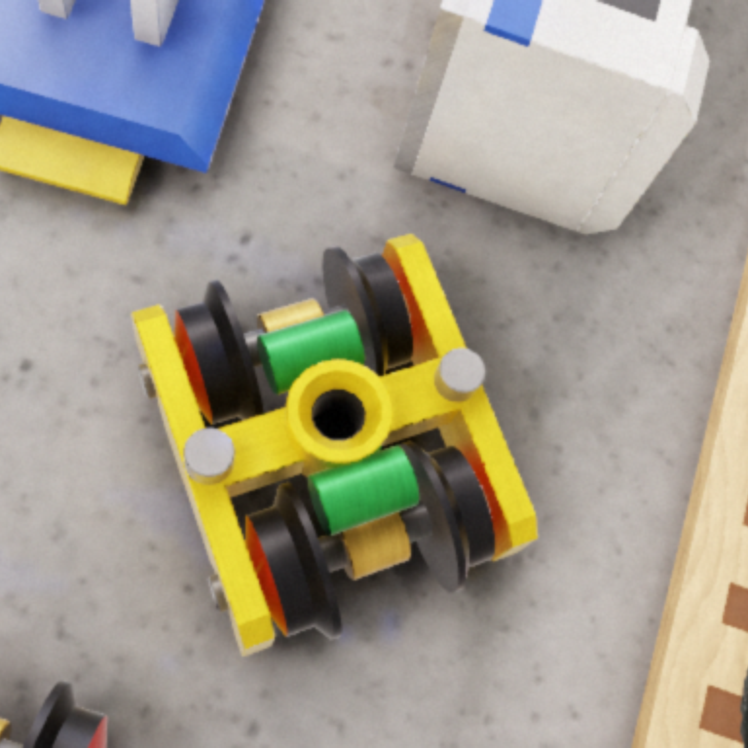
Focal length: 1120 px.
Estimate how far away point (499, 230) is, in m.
0.263
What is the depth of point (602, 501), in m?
0.245
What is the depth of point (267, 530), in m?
0.204
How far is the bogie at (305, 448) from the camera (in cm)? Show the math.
Real size: about 5.8 cm
Edges: (187, 489), (482, 387)
Size in pixels = sqrt((482 - 187)^2 + (489 - 387)^2) = 312 px
Depth = focal length * real size / size in pixels = 1120 * 5.8 / 312 = 20.8 cm
